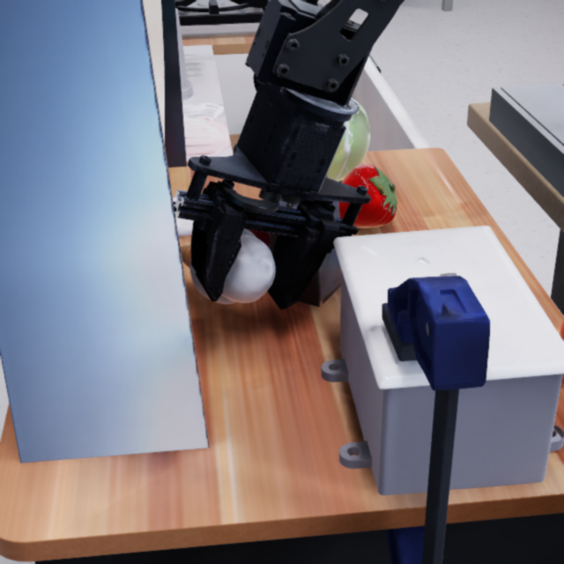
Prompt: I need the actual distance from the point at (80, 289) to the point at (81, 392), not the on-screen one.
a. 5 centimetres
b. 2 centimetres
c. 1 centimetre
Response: a

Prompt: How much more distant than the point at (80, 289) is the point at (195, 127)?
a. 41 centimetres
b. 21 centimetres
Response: a

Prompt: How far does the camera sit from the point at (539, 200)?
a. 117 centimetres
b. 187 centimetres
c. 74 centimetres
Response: c

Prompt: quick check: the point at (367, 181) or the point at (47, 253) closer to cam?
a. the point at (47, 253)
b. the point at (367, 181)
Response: a

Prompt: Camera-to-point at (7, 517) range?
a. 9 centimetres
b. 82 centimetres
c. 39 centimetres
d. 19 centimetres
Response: c

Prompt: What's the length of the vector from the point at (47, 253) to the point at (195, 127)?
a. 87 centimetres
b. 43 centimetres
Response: b

